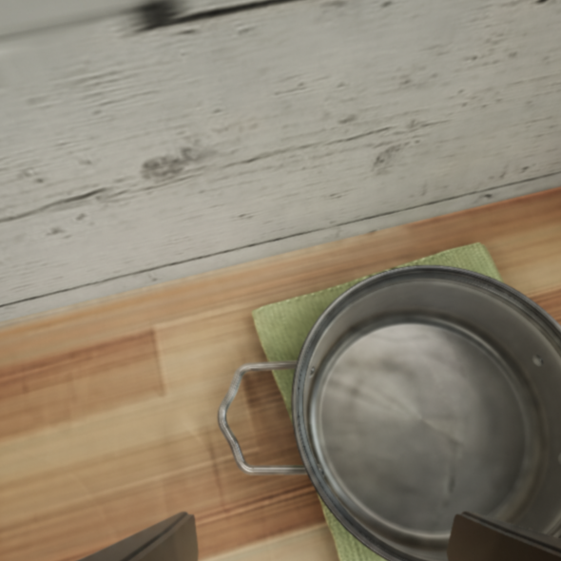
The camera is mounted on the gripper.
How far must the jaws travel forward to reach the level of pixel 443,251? 0.136 meters more.
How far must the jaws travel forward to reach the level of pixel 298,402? 0.062 meters more.
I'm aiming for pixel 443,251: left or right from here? That's right.
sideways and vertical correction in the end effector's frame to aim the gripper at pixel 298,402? You'd move 0.002 meters to the left and 0.019 meters down.
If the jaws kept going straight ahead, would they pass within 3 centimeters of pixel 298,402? Yep
